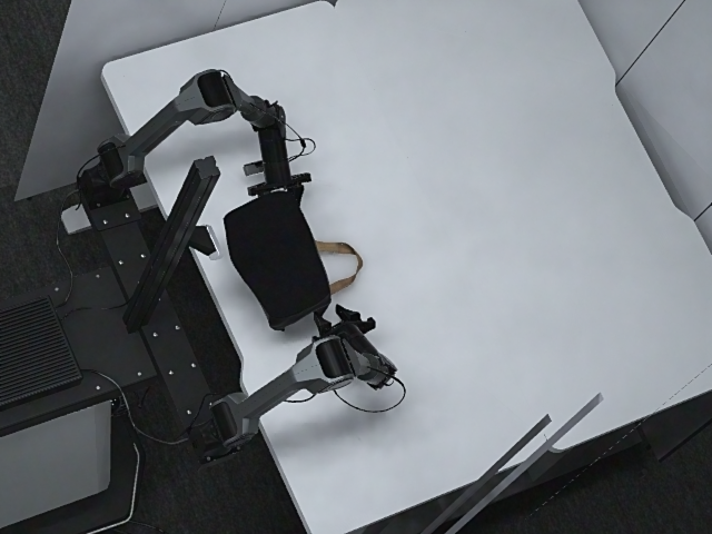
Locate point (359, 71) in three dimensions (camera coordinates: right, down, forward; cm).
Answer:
(0.9, -45.4, 494.8)

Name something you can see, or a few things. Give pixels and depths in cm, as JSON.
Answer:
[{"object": "black bag", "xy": [288, 284], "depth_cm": 447.6}]

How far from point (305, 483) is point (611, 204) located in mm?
1042

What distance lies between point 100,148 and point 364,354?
0.73m

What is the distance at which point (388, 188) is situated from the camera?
4.85m

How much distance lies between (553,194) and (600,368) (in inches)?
17.14

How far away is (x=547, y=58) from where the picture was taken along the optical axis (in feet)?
16.73

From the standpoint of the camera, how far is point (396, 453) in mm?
4605

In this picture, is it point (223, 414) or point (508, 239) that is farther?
point (508, 239)

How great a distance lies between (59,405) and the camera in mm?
4441

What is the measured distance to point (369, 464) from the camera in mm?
4579

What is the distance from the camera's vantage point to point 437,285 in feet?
15.71

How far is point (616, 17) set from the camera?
5.08 meters

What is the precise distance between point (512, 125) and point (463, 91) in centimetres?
13.9

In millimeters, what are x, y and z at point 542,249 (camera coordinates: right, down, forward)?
(429, -40, 4894)

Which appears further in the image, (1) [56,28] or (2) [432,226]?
(1) [56,28]

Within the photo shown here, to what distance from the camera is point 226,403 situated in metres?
4.34
